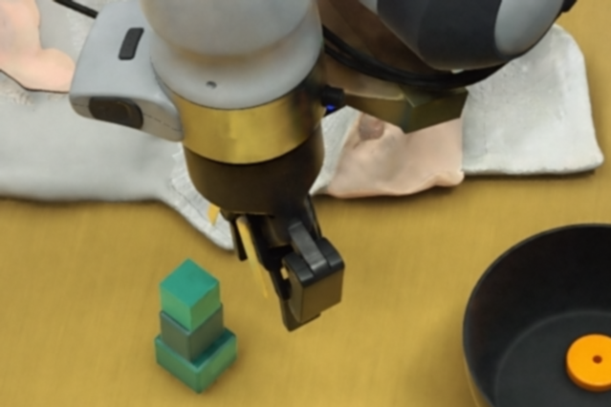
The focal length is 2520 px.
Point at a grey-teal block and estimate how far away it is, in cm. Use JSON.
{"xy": [174, 332], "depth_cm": 152.9}
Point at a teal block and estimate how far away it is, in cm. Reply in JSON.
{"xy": [209, 367], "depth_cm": 155.1}
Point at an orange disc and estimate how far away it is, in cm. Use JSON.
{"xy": [580, 351], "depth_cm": 157.4}
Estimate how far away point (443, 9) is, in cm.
118.4
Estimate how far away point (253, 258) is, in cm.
138.7
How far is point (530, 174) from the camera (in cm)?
165.6
